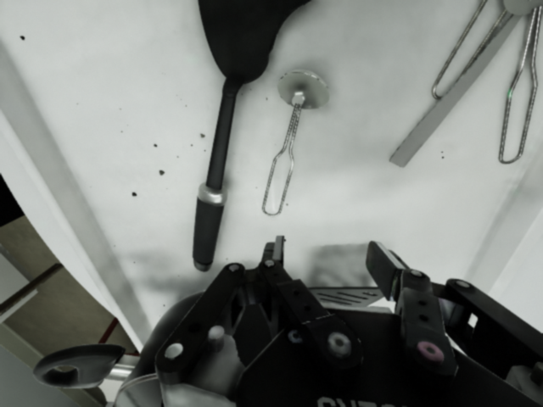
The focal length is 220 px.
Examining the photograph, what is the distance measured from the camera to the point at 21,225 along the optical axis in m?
1.218

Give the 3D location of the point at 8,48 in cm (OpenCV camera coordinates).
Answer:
(-20.2, -11.9, 16.9)

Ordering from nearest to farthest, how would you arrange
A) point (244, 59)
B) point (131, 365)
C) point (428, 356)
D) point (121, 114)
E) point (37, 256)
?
point (428, 356)
point (244, 59)
point (121, 114)
point (131, 365)
point (37, 256)

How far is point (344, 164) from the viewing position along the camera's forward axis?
7.59 inches

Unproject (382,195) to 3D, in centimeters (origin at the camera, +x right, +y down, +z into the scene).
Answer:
(10.3, -0.8, 20.4)

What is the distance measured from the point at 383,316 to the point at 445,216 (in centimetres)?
17.6

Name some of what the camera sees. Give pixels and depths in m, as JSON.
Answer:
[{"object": "black handled utensil", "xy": [238, 26], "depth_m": 0.148}, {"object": "black pot", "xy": [113, 364], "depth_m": 0.203}, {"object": "wire handled utensil", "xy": [533, 8], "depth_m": 0.132}, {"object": "small metal utensil", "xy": [294, 85], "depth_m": 0.162}]

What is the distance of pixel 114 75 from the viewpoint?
0.565ft

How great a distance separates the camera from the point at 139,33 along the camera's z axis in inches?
6.19

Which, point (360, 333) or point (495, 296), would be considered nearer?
point (360, 333)

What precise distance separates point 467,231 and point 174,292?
1.140ft

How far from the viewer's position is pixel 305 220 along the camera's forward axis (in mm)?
224

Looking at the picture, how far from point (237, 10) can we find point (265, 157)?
0.333 feet

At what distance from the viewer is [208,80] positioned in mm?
169

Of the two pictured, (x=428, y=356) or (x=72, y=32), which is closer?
(x=428, y=356)

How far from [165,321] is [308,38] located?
0.298 metres

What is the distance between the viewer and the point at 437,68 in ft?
0.504

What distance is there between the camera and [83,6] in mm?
152
